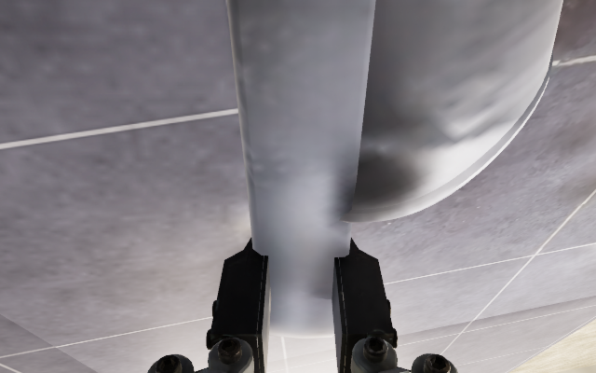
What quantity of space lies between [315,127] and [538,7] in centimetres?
5.3

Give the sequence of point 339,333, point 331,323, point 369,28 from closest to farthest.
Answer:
point 369,28, point 339,333, point 331,323

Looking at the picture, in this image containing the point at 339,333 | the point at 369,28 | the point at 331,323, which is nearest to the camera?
the point at 369,28

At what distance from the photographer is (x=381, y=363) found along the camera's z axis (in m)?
0.100

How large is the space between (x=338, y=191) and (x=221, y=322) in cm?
4.3

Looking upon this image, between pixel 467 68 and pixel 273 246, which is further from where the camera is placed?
pixel 273 246

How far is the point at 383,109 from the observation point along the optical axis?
0.101 meters

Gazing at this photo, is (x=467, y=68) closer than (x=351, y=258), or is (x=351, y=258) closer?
(x=467, y=68)

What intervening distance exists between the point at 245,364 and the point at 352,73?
6.7 centimetres

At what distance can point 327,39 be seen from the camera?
8.8 centimetres

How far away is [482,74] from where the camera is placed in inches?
3.78

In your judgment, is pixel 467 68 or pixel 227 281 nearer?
pixel 467 68

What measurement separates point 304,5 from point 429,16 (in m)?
0.025

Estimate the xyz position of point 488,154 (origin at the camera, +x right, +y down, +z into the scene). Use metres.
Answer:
(0.046, -0.008, 0.109)

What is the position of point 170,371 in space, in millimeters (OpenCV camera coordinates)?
(-27, 39, 94)

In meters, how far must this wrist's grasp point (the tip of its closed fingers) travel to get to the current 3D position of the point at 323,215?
0.043

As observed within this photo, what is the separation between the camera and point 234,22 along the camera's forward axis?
0.089m

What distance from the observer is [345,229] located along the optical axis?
0.407ft

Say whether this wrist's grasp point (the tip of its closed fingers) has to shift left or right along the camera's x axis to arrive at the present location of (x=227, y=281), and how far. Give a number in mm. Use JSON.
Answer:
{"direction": "left", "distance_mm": 20}

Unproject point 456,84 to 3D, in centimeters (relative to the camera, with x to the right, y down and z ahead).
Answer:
(3.4, -2.2, 9.6)

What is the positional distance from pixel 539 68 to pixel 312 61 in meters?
0.057

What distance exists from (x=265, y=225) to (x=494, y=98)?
6.5 centimetres

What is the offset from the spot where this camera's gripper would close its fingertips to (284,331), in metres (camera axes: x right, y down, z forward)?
(-0.006, 0.041, -0.002)

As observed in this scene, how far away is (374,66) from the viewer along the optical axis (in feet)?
0.316

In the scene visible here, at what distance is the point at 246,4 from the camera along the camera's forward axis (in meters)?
0.085

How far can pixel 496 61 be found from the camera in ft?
0.314

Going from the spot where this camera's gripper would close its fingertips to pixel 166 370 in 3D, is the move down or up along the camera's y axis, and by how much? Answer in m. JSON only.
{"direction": "down", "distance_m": 0.028}
